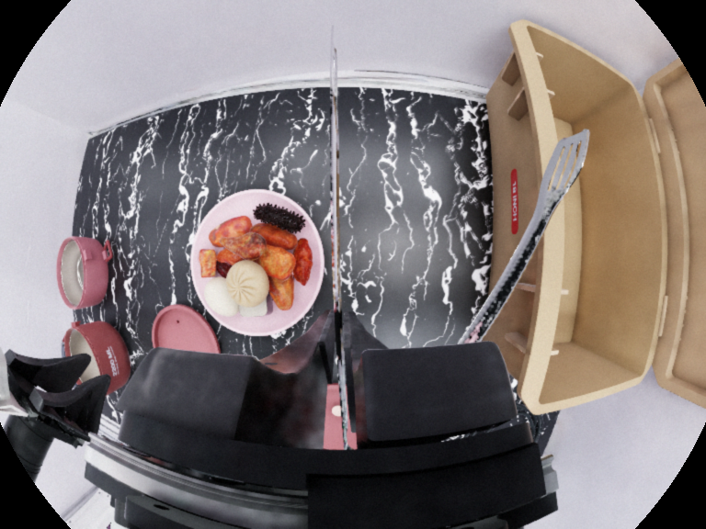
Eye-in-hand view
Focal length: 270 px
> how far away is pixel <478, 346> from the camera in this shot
Roughly 3.4 cm from the viewpoint.
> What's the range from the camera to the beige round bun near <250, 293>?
About 29.8 cm.
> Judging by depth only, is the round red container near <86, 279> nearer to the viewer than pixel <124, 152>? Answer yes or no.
yes
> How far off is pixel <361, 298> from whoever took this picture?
It's about 36.2 cm away.
